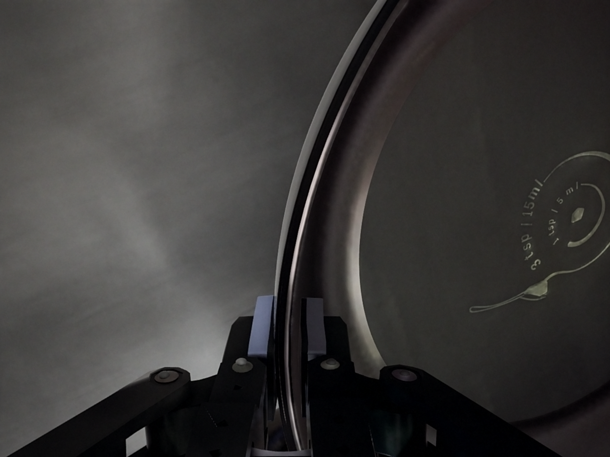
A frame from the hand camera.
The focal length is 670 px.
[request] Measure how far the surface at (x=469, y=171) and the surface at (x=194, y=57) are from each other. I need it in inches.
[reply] about 4.4 in
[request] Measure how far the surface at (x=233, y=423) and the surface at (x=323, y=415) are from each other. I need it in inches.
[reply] about 0.7 in
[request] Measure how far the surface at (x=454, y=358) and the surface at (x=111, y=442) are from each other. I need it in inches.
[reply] about 6.9 in
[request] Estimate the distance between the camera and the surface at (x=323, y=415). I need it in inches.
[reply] about 5.5 in
